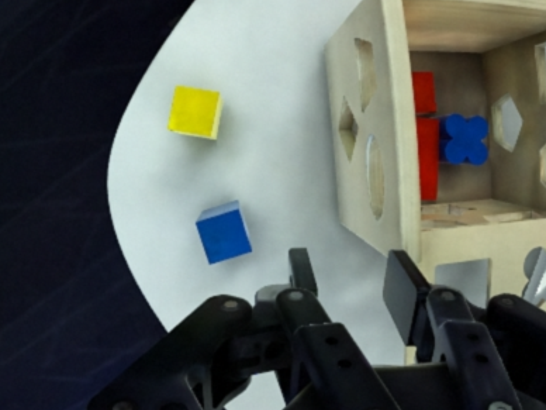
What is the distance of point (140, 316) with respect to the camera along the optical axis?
1.11m

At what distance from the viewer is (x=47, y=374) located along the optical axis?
3.640ft

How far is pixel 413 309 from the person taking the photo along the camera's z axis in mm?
137

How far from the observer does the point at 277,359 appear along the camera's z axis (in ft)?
0.40

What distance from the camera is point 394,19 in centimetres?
19.2

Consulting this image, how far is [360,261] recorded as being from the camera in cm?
35.3

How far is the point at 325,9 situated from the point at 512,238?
22.0 centimetres

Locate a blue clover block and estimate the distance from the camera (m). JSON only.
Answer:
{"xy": [453, 140], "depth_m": 0.292}

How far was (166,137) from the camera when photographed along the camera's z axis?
0.33 meters

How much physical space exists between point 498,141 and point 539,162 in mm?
61

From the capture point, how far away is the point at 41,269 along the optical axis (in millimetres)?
1075

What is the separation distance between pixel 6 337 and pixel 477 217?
1.27 metres

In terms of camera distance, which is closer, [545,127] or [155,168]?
[545,127]

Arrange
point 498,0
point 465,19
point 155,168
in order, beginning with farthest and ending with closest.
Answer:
point 155,168 → point 465,19 → point 498,0

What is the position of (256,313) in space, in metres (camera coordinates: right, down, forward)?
(-0.005, 0.031, 0.125)

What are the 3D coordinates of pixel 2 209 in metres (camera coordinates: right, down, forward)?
(-0.725, 0.002, 1.047)

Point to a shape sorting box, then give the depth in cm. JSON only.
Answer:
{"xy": [380, 195], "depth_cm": 25.7}

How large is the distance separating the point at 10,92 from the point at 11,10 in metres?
0.23

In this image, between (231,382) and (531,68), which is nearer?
(231,382)
